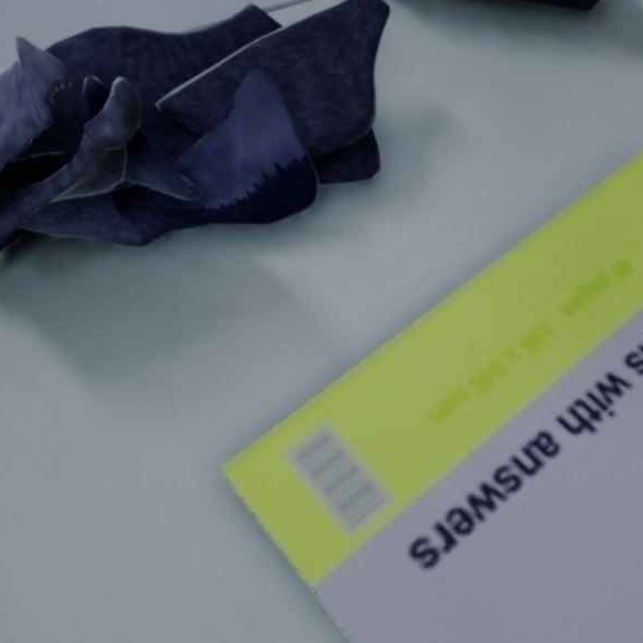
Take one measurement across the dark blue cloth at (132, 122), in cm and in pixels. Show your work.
True span ≈ 7.4 cm
Edge pixels: (115, 26), (153, 241)
Span in pixels = √((153 - 115)² + (241 - 26)²) = 218 px
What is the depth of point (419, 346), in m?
0.213
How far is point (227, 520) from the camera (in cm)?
20.1
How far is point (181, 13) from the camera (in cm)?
31.1
